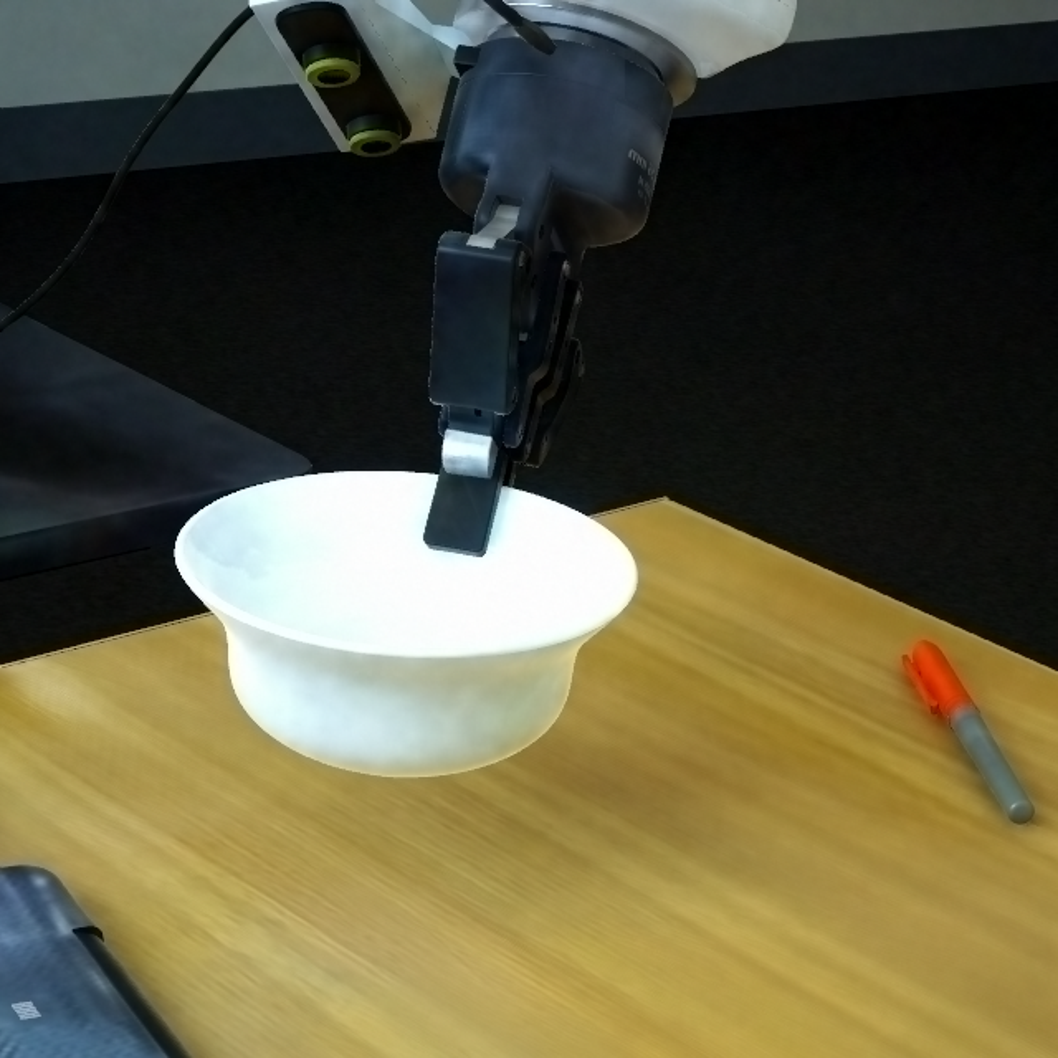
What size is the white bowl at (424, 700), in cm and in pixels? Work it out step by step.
Real span ≈ 11.9 cm
Edge pixels: (223, 624), (607, 624)
Span in the image = 607 - 223 = 384 px
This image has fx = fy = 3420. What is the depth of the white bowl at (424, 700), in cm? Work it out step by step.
Depth = focal length · real span / span in the image = 3420 · 11.9 / 384 = 106.0 cm
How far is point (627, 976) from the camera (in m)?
1.06
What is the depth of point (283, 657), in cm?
105.5
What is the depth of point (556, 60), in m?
1.16
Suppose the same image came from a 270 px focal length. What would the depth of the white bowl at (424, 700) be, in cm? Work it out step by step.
Depth = focal length · real span / span in the image = 270 · 11.9 / 384 = 8.4 cm
